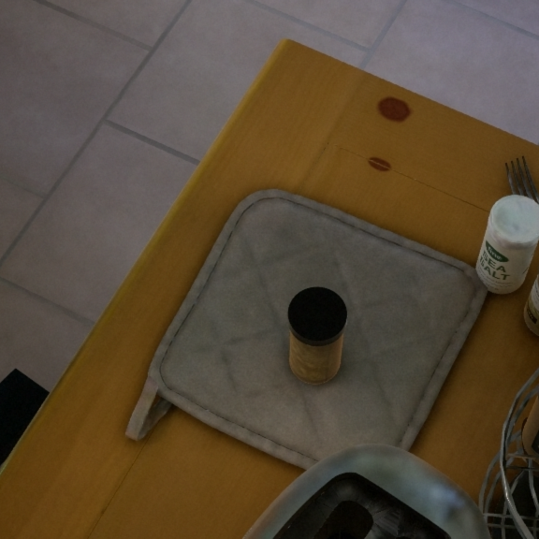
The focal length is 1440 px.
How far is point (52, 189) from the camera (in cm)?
220.4
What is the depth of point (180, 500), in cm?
107.1
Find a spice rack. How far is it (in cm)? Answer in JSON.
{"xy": [537, 504], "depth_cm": 91.8}
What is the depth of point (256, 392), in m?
1.101
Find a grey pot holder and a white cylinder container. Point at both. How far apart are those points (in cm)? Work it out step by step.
Grey pot holder: at (403, 360), depth ≈ 111.5 cm
White cylinder container: at (510, 266), depth ≈ 110.7 cm
Difference across the image ≈ 10.9 cm
Depth difference = 111.5 - 110.7 = 0.8 cm
Total distance = √(difference across the image² + depth difference²) = √(10.9² + 0.8²) = 10.9 cm
